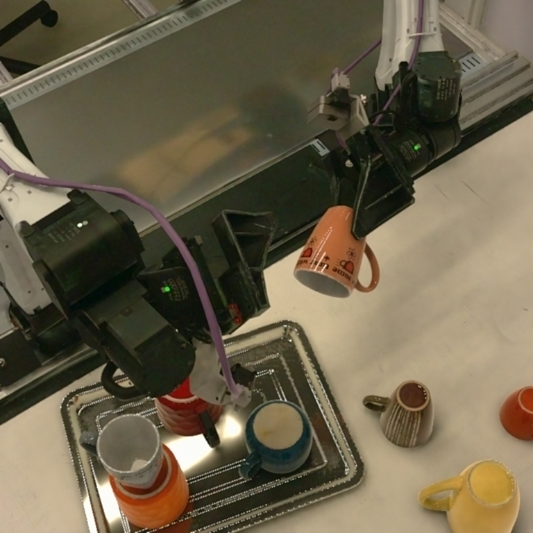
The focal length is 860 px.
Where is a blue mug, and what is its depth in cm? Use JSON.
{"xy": [270, 441], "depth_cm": 106.6}
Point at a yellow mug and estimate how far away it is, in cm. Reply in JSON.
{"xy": [490, 491], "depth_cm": 98.4}
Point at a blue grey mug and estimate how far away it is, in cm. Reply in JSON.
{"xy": [139, 436], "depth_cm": 100.9}
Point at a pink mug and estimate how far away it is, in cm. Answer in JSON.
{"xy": [325, 267], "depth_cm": 93.4}
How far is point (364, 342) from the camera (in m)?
1.21
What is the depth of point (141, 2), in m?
1.65
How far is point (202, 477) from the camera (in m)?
1.11
